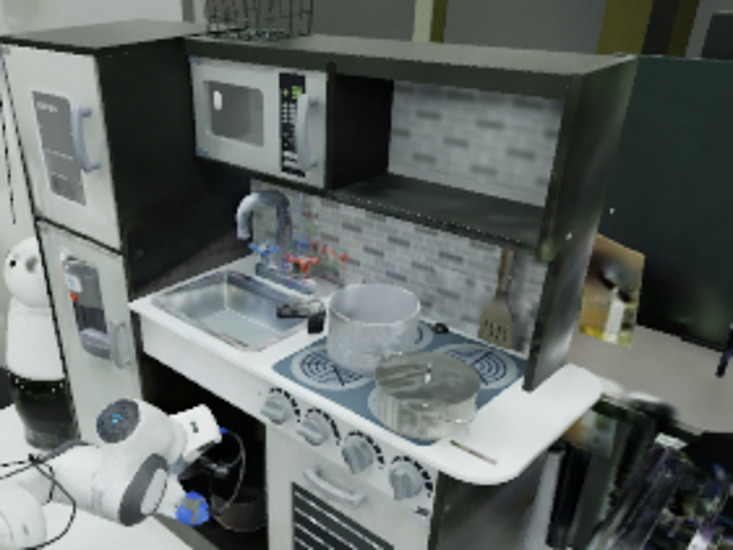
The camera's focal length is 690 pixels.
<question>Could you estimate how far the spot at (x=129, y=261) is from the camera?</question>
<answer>106.4 centimeters</answer>
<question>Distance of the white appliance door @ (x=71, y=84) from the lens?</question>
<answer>100.3 centimeters</answer>
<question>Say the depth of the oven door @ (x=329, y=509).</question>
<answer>95.3 centimeters</answer>
